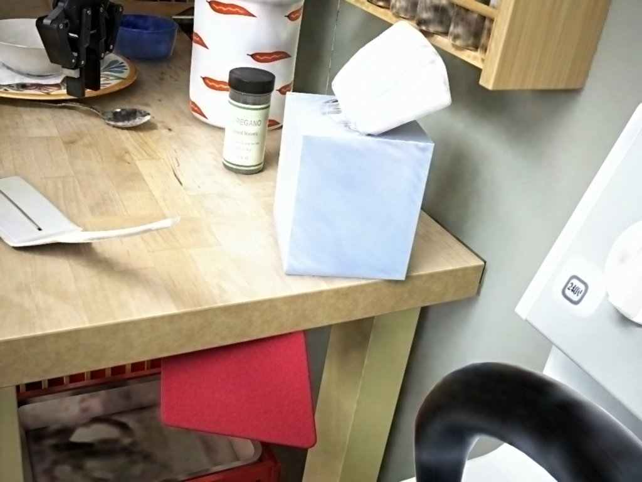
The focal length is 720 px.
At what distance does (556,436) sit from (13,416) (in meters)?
0.555

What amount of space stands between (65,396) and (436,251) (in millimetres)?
612

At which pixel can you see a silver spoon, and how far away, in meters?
(126, 115), 0.898 meters

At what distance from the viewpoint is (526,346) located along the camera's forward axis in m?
0.683

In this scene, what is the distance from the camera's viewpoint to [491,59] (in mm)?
538

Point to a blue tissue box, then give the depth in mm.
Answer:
(372,150), 589 mm

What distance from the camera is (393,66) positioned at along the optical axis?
579 mm

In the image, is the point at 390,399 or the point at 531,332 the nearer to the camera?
the point at 531,332

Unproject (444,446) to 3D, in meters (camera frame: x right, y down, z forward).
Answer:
(0.046, 0.076, 0.267)

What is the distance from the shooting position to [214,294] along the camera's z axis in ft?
1.960

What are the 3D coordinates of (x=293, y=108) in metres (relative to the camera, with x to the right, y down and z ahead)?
(-0.024, -0.115, 0.627)

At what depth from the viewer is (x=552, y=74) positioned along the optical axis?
1.848ft

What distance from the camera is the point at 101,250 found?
0.633 meters

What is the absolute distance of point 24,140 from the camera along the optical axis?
2.659ft

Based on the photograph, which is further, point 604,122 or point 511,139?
point 511,139

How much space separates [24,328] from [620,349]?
401 mm

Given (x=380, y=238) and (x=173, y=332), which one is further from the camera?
(x=380, y=238)

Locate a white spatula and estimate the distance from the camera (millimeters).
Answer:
[22, 210], 666 millimeters

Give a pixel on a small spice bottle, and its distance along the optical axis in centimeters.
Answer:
[250,112], 77.4 centimeters

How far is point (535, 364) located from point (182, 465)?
54.5 centimetres

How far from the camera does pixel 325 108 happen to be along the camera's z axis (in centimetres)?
63.8
